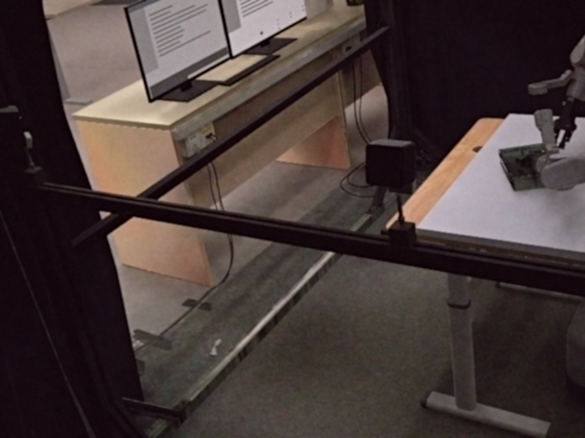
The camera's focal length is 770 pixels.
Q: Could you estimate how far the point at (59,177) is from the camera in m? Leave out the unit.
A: 2.12
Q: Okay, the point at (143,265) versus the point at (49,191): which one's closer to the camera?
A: point at (49,191)
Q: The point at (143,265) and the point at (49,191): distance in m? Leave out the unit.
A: 1.72
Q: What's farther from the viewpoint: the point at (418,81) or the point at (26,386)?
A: point at (418,81)
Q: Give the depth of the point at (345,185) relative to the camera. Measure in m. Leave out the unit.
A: 3.93
